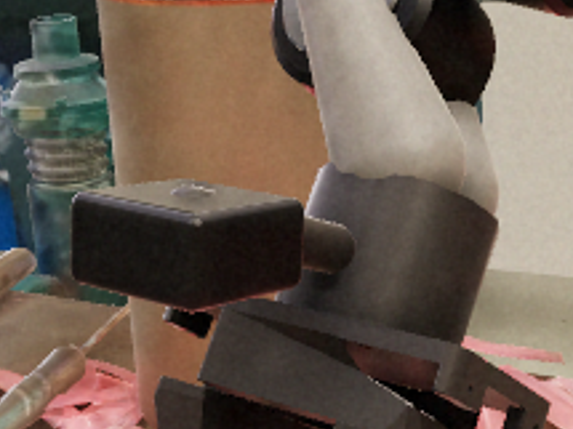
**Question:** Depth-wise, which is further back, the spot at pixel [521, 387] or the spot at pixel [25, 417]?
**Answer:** The spot at pixel [25, 417]

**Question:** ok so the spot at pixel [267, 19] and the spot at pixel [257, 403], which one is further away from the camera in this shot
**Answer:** The spot at pixel [267, 19]

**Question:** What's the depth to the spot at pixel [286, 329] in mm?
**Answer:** 366 millimeters

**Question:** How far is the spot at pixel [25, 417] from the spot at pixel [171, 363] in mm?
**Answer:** 77 millimeters

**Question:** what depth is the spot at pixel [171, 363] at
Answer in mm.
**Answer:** 607 millimeters

